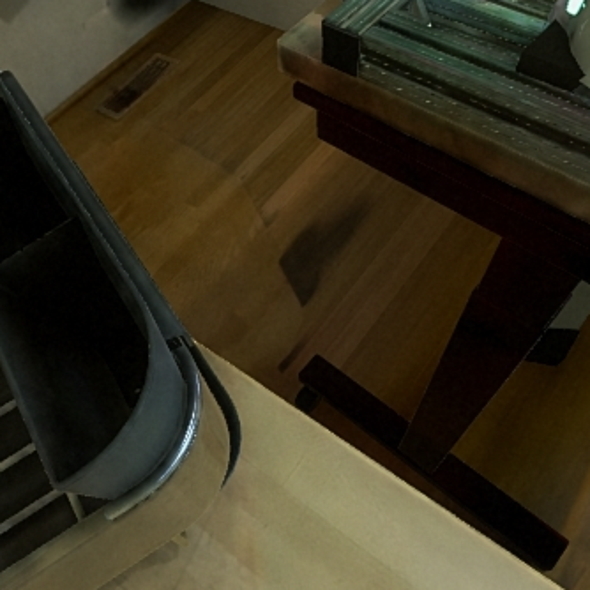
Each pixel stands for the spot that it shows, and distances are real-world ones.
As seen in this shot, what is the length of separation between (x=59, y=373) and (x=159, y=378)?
61 millimetres

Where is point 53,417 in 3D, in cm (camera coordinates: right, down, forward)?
(-8.4, 4.6, 16.5)

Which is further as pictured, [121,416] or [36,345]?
[121,416]

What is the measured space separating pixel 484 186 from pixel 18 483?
17.21 inches

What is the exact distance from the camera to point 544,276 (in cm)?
51.4

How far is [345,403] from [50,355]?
1002 millimetres

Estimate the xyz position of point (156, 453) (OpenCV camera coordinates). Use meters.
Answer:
(-0.051, 0.061, 0.173)

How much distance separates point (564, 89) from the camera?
416 mm

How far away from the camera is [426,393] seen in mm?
825

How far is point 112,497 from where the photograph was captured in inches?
6.63

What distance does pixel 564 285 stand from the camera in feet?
1.66

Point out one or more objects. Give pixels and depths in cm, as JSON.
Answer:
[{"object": "dark grey utensil holder", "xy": [87, 299], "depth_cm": 24.1}]

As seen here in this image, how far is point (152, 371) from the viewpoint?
0.16 meters

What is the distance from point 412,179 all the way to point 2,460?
450 mm

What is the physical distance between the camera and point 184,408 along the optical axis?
196 millimetres

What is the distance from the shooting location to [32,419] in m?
0.15
